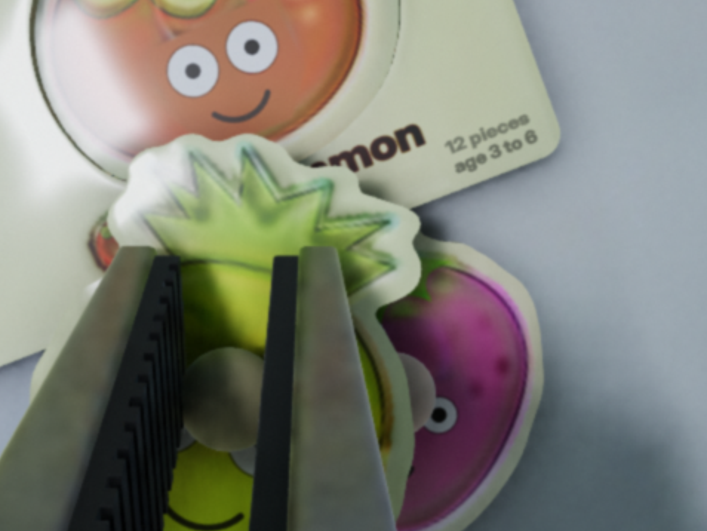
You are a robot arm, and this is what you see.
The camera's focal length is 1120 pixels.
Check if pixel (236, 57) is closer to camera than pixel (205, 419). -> no
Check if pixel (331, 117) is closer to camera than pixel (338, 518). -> no
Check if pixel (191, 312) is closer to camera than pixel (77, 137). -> yes
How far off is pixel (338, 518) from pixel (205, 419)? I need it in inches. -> 1.9 in
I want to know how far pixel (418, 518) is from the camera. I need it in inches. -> 6.9 in
